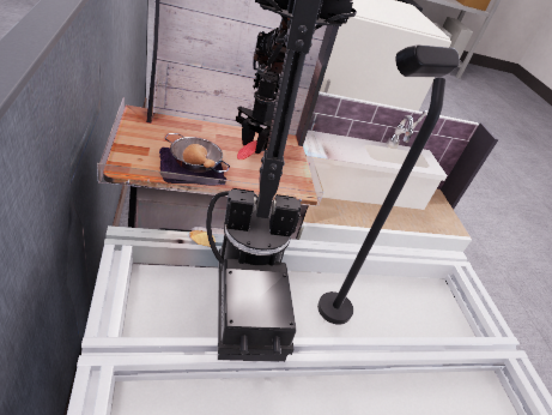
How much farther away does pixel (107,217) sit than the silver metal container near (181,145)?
~0.414m
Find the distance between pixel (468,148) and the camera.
~1.119m
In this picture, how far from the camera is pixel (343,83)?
~1.537m
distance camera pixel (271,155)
~0.523m
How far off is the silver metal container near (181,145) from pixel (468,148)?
~0.757m
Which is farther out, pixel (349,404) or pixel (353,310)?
pixel (353,310)
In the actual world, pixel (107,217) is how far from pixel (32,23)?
~0.671m
